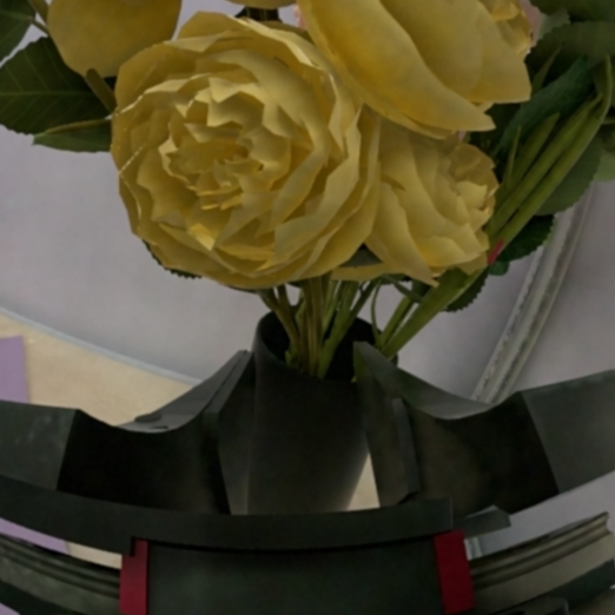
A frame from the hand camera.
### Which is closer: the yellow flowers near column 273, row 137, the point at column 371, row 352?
yellow flowers near column 273, row 137

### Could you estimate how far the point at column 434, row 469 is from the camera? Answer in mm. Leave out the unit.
64

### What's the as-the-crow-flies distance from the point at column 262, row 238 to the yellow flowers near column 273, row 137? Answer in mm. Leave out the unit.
22

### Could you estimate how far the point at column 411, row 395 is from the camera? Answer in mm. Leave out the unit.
82

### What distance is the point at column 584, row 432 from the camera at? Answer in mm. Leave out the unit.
28

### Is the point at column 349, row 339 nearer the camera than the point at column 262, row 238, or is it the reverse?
point at column 262, row 238

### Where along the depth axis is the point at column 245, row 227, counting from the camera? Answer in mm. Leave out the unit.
64

